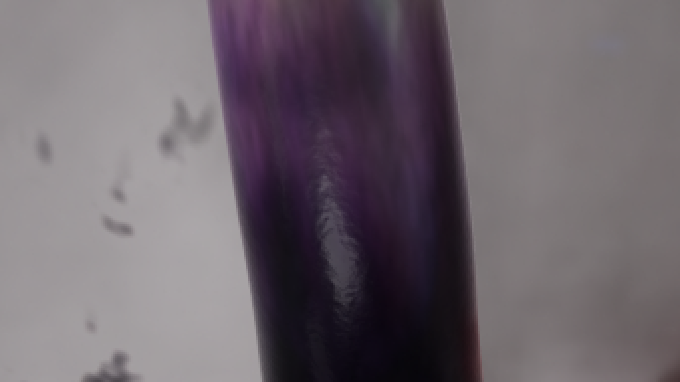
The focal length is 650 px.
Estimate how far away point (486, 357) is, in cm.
18.1
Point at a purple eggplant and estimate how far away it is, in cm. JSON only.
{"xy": [345, 56], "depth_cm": 6.6}
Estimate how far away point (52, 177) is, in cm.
15.7
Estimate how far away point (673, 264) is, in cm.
16.7
